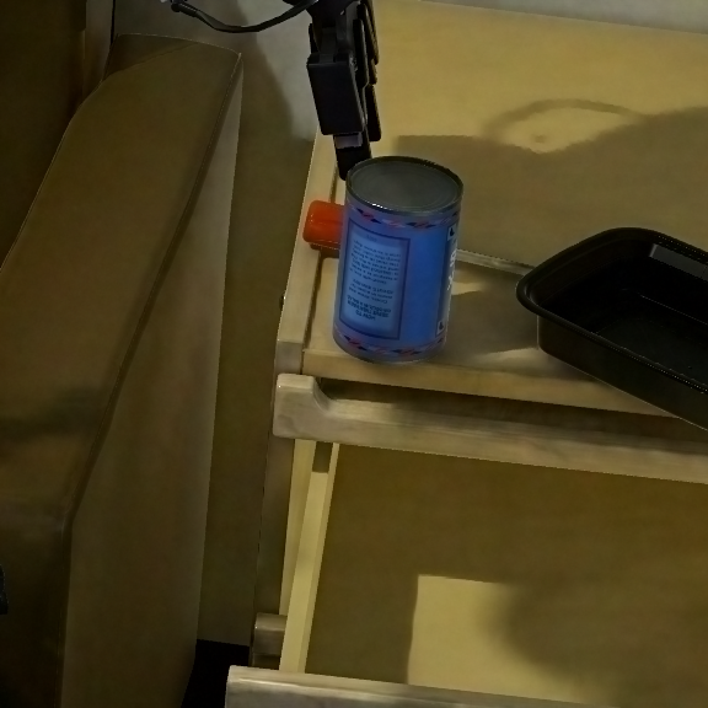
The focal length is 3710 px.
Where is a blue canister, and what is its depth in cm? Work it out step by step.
Pixel: (403, 305)
Edges: (385, 364), (408, 156)
Apparent span = √((408 - 385)² + (364 - 156)²) = 209 px
Physical span ≈ 13.5 cm
Distance = focal length × physical span / apparent span = 3710 × 13.5 / 209 = 239.6 cm
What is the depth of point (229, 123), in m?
2.797
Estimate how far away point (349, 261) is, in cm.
235.0
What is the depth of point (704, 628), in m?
2.483
